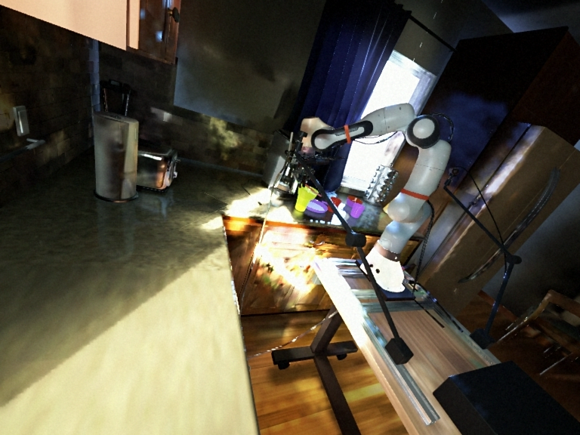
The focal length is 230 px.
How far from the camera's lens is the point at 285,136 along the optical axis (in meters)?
1.330

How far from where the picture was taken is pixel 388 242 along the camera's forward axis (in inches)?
40.39

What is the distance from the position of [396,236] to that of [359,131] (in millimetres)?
480

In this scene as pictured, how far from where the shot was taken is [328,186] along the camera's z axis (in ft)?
5.655

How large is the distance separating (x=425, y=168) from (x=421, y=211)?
172 mm

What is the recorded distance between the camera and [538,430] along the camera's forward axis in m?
0.581

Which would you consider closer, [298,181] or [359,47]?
[298,181]

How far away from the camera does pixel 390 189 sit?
6.359ft

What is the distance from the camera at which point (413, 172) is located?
94.9cm

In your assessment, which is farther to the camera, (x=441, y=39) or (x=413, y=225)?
(x=441, y=39)

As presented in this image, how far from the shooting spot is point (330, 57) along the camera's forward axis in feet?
4.484

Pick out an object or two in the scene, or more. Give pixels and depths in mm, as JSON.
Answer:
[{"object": "tall metallic cylinder", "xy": [114, 154], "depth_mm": 755}]

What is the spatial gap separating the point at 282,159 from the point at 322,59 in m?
0.669

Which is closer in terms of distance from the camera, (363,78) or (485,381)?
(485,381)

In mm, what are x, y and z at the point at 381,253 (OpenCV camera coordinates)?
(421, 165, 1044)

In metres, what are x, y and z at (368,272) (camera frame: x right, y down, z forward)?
(0.227, 0.159, 0.660)

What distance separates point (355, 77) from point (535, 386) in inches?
65.44

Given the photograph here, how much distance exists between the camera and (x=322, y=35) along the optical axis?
1302 mm
